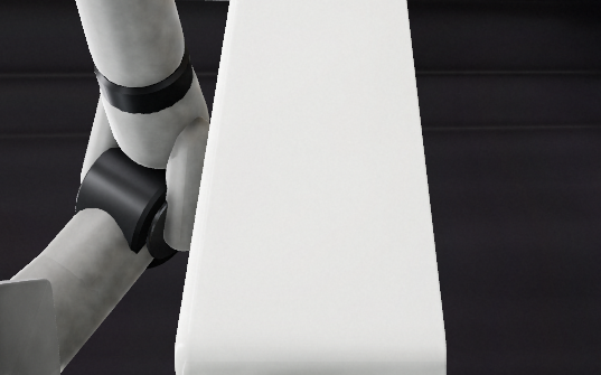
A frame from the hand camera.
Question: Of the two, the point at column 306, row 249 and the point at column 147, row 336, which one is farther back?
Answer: the point at column 147, row 336

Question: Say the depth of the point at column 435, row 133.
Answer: about 1.50 m

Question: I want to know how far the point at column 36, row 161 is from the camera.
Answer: about 1.50 m

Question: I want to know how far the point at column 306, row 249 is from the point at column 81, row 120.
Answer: about 1.56 m

